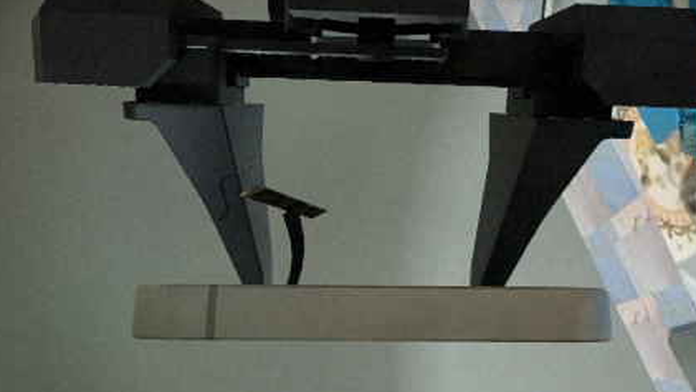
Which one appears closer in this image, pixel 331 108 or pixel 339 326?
pixel 339 326

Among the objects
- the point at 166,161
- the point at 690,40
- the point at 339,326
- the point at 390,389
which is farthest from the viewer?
the point at 166,161

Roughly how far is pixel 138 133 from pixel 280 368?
3.087 feet

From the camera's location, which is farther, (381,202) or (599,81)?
(381,202)

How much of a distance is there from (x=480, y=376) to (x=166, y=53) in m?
1.550

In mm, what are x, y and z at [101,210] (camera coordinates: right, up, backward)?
(-808, -49, -1808)

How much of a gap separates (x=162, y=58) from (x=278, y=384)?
1.553 m

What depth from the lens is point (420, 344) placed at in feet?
5.154

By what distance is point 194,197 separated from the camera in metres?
1.792

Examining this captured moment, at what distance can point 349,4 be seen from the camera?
14.2 centimetres

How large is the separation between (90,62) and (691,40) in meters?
0.158

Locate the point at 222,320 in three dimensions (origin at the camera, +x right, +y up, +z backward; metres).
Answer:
(-0.017, -0.017, -0.073)

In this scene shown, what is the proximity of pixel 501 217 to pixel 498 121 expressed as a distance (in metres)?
0.041

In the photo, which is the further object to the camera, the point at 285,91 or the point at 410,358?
the point at 285,91

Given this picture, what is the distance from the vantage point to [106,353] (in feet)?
5.427

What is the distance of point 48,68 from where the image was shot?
14.6cm

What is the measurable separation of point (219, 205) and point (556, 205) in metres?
1.657

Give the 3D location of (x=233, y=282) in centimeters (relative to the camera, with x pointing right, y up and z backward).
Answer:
(-35.3, -26.7, -168.7)

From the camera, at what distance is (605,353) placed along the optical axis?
1.513 m

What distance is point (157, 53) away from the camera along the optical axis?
0.144m

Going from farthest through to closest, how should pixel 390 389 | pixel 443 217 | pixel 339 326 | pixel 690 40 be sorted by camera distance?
pixel 443 217
pixel 390 389
pixel 690 40
pixel 339 326

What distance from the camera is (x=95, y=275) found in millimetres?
1738

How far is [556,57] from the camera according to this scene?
0.165 meters
